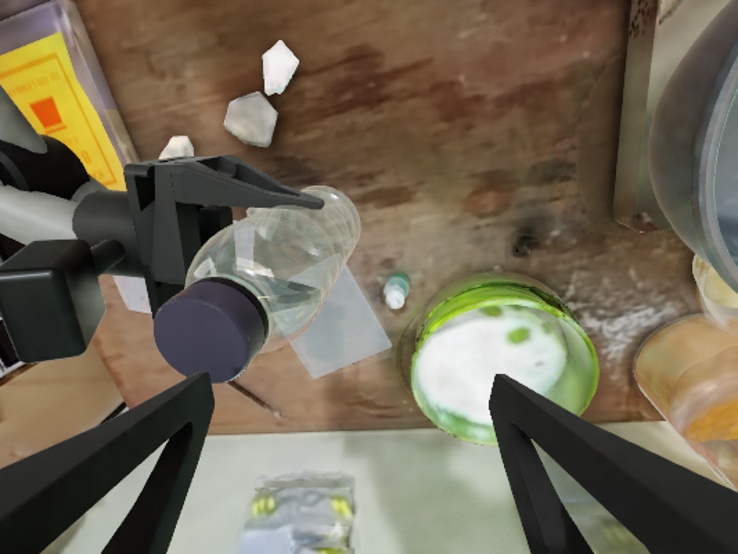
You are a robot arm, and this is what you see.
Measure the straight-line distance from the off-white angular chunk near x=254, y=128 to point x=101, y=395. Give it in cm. 51.2 cm.
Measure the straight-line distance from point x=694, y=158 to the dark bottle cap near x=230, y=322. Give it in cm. 20.4 cm.
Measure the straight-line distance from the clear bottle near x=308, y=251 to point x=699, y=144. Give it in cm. 17.7 cm.
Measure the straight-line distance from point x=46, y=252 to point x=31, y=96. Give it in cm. 28.4 cm.
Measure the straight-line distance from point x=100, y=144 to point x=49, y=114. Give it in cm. 5.0 cm.
